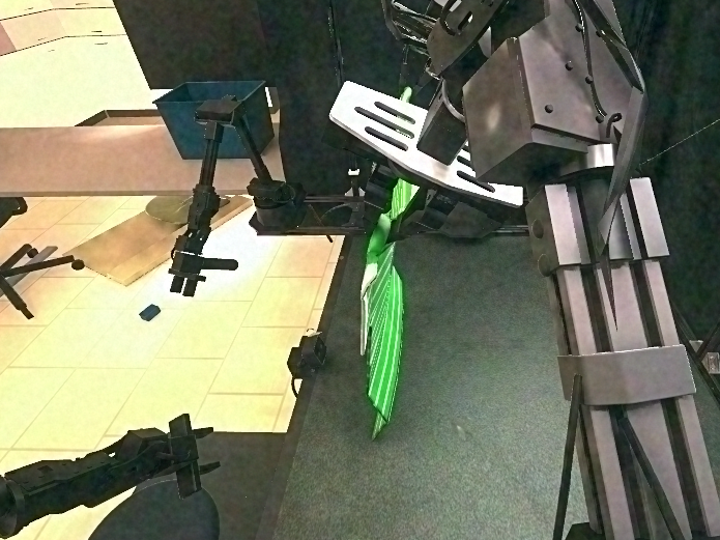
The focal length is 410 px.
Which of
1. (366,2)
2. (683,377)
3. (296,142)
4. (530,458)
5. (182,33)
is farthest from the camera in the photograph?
(182,33)

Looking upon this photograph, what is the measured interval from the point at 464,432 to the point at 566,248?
24.32 inches

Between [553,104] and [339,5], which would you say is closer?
[553,104]

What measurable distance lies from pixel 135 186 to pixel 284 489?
1347 mm

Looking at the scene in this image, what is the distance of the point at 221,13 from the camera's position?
1.64 m

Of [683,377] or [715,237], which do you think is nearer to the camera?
[683,377]

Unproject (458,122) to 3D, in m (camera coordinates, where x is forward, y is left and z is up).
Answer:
(0.247, -0.064, 0.094)

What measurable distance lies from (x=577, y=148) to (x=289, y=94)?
1203 millimetres

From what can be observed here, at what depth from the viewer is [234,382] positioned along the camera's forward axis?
5.865 ft

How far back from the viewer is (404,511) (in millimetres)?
618

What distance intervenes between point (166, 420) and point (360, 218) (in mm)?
1122

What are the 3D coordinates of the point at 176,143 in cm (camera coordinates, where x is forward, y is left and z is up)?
(171.3, 70.5, 50.9)

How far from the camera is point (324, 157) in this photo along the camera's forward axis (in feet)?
4.13

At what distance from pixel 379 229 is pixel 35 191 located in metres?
1.79

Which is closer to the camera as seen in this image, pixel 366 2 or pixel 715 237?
pixel 715 237

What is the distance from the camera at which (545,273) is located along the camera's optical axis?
0.16 m

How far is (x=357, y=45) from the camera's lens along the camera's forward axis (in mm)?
1004

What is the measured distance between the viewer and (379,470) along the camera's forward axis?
66.9 centimetres

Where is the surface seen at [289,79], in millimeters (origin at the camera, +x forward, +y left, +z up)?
(1181, 191, 550)

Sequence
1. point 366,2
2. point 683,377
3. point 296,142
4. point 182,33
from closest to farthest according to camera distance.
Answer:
point 683,377 < point 366,2 < point 296,142 < point 182,33

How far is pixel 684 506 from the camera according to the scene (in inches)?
5.11

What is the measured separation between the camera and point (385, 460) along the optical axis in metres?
0.68

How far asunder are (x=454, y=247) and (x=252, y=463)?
3.441 ft
